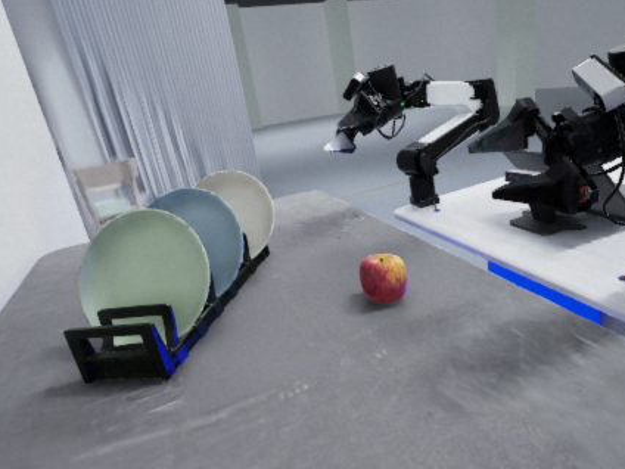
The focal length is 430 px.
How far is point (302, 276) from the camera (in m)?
0.775
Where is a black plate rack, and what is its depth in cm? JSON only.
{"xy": [123, 365], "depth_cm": 54.2}
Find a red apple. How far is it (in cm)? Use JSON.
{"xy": [383, 285], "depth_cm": 61.8}
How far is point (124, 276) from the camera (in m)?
0.622
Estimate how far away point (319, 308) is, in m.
0.655
